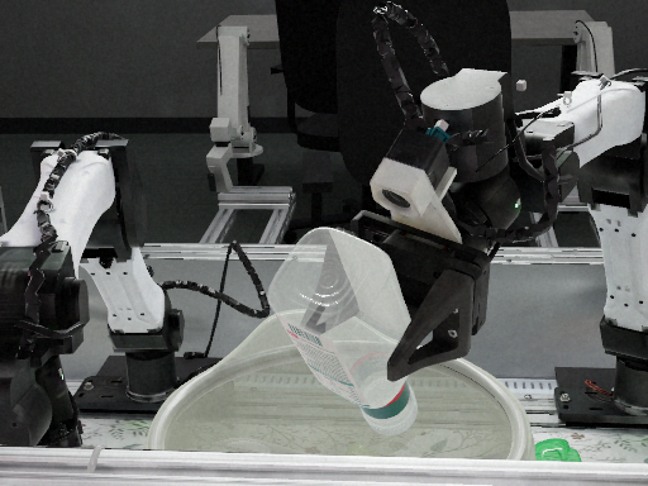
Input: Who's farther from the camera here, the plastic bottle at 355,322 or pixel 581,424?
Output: pixel 581,424
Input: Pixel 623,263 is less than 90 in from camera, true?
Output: yes
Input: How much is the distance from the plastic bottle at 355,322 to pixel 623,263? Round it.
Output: 23 in
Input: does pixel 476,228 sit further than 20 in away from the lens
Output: yes
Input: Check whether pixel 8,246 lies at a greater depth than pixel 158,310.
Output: no
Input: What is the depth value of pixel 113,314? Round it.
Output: 46 in
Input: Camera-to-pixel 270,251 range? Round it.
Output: 71 in
